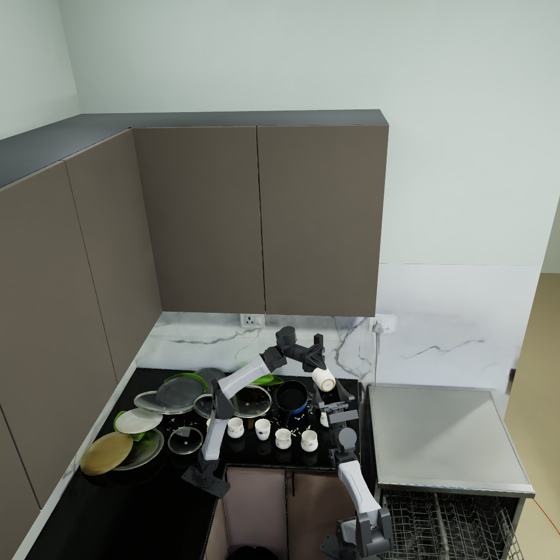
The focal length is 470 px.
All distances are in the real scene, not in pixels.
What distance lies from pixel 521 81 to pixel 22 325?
1.791 metres

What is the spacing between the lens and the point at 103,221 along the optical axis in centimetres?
139.1

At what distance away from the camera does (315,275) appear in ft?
5.812

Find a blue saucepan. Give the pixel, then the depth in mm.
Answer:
(297, 400), 2240 mm

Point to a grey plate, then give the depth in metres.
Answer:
(169, 393), 2.297 metres

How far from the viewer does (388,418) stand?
85.60 inches

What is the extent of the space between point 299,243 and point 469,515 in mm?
1777

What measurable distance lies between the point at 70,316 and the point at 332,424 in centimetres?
84.8

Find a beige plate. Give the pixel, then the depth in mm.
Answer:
[95,459], 1961 mm

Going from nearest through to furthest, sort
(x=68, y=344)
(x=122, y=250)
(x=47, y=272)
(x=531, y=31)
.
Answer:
(x=47, y=272)
(x=68, y=344)
(x=122, y=250)
(x=531, y=31)

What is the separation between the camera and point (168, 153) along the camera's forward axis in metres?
1.614

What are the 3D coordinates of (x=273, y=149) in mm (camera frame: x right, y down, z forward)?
(-23, -433, 1572)

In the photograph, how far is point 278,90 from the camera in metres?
1.818

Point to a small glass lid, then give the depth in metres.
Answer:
(183, 439), 2.041 metres

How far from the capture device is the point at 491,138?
5.978 ft

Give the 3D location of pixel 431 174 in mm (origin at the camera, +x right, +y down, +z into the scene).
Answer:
(607, -423, 1907)

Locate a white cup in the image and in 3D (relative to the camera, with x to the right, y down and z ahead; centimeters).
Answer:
[322, 378], at (14.0, 32.7, 157.2)

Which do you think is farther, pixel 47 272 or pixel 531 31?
pixel 531 31

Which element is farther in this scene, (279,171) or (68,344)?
(279,171)

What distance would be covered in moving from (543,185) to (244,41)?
128.6cm

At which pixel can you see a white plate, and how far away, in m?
[149,421], 2.151 m

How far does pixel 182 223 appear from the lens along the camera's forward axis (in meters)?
1.729

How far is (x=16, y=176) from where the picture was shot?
1.054 metres
